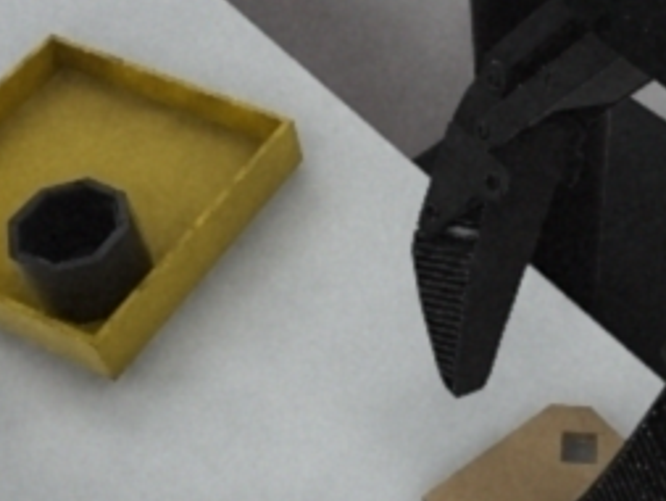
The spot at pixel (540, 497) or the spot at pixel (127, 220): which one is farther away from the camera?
It's the spot at pixel (127, 220).
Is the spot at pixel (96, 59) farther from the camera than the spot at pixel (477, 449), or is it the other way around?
I'd go with the spot at pixel (96, 59).
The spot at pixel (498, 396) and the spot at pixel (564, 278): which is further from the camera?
The spot at pixel (564, 278) is further.
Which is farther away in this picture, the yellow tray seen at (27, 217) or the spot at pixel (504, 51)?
My answer is the yellow tray seen at (27, 217).
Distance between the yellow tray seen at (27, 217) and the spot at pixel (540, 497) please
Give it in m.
It comes to 0.196 m.
